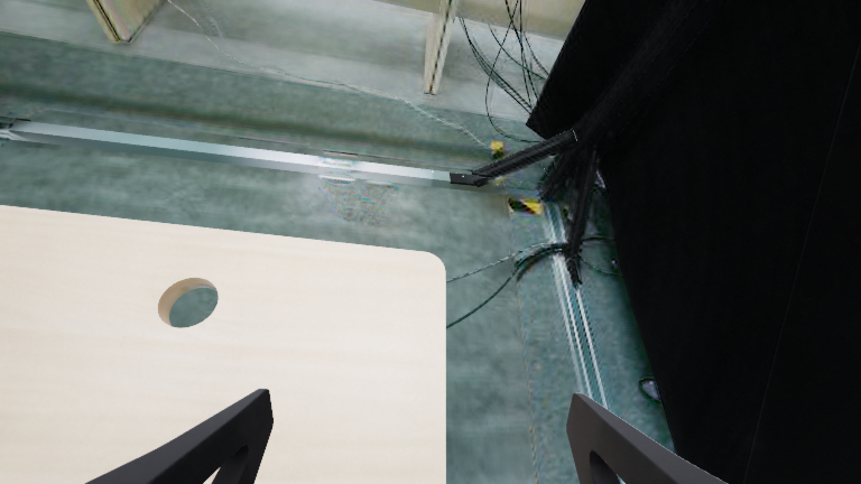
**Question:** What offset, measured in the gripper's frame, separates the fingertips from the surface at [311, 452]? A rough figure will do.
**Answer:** The fingertips need to go 10cm to the left, 18cm down and 14cm forward.

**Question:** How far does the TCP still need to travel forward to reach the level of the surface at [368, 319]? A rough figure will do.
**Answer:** The surface at [368, 319] is 23cm ahead.

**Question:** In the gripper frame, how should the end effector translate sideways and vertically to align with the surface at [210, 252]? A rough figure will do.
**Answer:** In the end effector's frame, pointing the fingers straight at the surface at [210, 252] calls for a shift of 22cm to the left and 5cm down.

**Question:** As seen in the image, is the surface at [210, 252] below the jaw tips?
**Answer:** No.

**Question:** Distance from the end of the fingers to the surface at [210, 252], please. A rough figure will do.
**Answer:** Something like 34cm.

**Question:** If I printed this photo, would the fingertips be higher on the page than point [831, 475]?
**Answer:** Yes.

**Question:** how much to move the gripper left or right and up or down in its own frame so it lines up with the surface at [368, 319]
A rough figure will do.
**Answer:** In the end effector's frame, pointing the fingers straight at the surface at [368, 319] calls for a shift of 6cm to the left and 11cm down.

